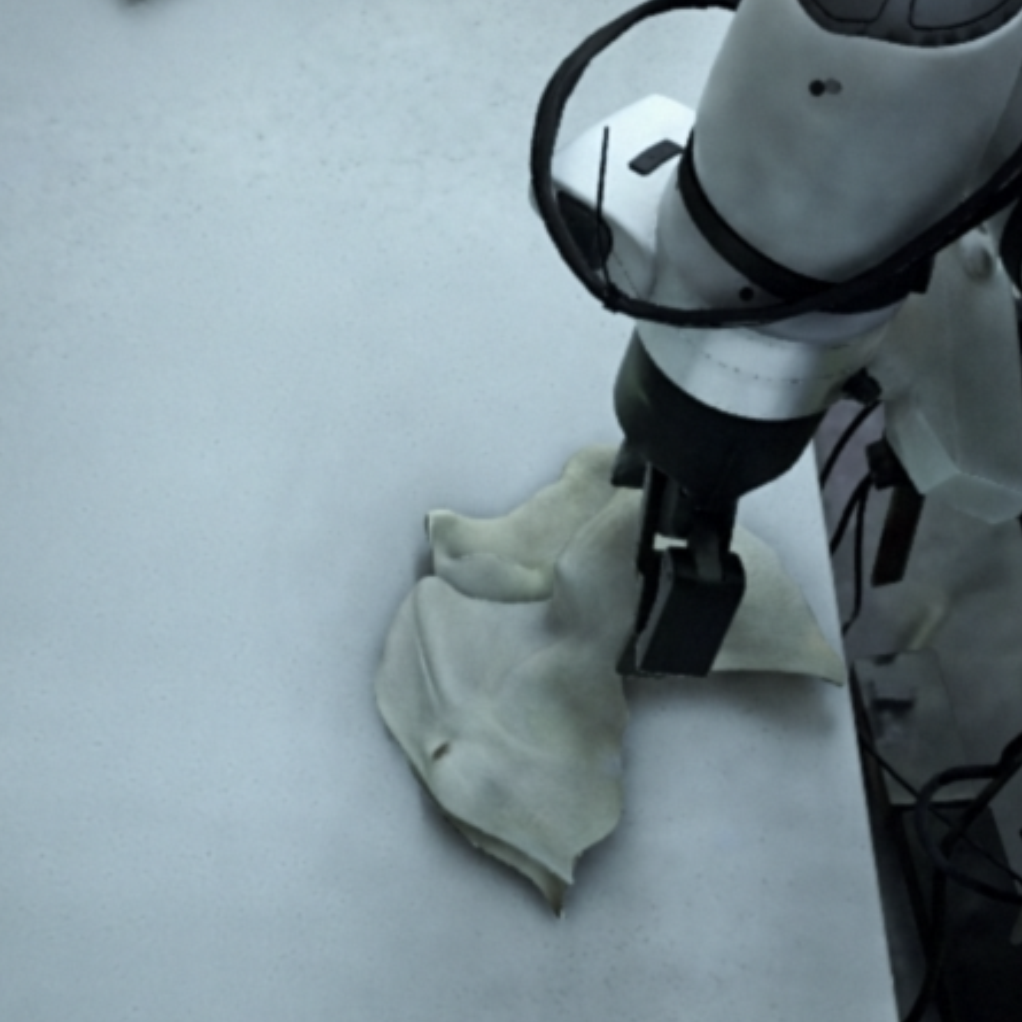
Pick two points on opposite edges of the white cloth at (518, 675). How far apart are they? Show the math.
Physical span ≈ 10.9 cm
Opposite edges: (377, 666), (622, 683)
Span in the image = √((622 − 377)² + (683 − 666)²) = 246 px
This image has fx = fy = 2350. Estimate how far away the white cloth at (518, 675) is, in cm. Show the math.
Depth = focal length × physical span ÷ span in the image = 2350 × 10.9 ÷ 246 = 104.1 cm
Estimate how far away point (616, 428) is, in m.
1.08
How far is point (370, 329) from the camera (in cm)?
111.6
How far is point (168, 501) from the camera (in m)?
1.08
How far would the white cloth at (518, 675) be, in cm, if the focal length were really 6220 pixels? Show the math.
Depth = focal length × physical span ÷ span in the image = 6220 × 10.9 ÷ 246 = 275.6 cm
